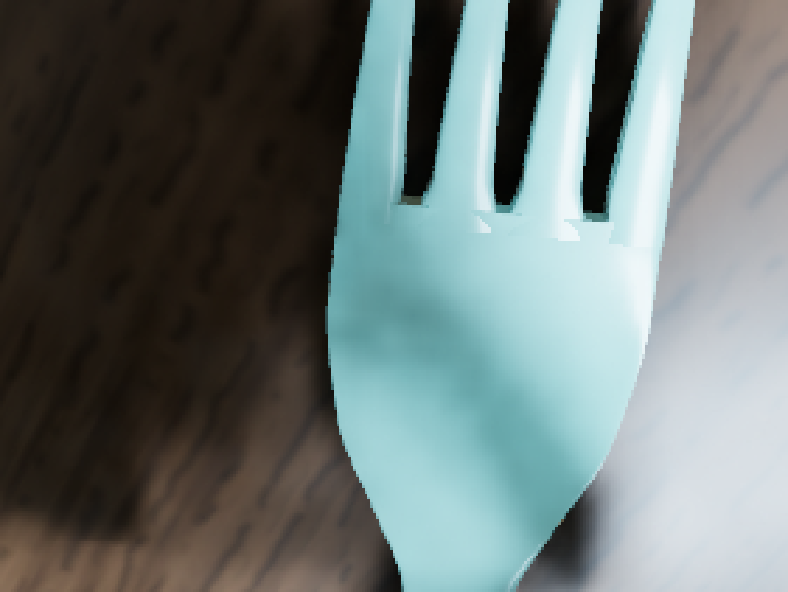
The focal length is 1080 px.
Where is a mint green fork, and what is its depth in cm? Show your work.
Location: (447, 340)
Endpoints: (331, 362), (627, 401)
Size in pixels = sqrt((627 - 331)^2 + (401 - 362)^2) = 299 px
Real size ≈ 2.6 cm
Distance from the camera = focal length * real size / size in pixels = 1080 * 2.6 / 299 = 9.4 cm
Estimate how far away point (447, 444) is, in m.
0.096
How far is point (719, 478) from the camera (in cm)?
10.1
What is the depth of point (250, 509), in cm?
10.6
